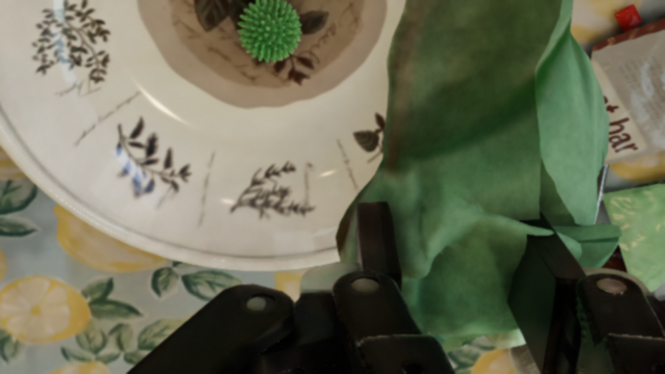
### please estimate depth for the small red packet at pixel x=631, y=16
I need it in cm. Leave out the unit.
49.4

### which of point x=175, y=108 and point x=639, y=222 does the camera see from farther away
point x=639, y=222

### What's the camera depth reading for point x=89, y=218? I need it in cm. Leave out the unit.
46.8

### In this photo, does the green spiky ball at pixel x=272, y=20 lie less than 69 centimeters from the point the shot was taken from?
yes

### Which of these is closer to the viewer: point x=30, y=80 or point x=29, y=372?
point x=30, y=80

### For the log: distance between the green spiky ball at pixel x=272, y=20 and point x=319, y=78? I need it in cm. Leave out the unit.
7.0

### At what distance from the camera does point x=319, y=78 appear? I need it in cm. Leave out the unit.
49.2

